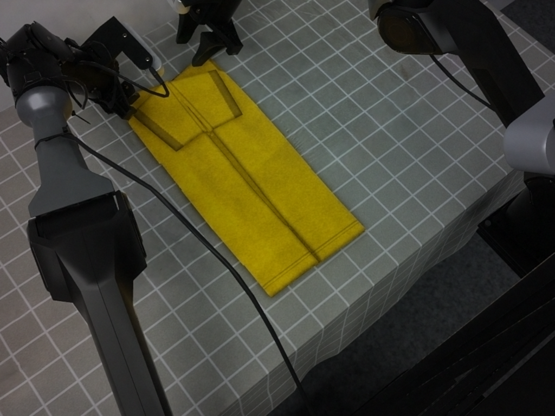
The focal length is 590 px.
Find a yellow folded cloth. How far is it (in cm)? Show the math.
Location: (259, 187)
Edges: (195, 208), (282, 134)
Apparent span = √((282 − 195)² + (208 − 134)²) = 114 px
True span ≈ 17.9 cm
Distance from the camera = focal length × true span ÷ apparent span = 590 × 17.9 ÷ 114 = 92.6 cm
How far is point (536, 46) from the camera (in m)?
1.024
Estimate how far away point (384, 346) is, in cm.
153.5
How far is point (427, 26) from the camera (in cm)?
65.9
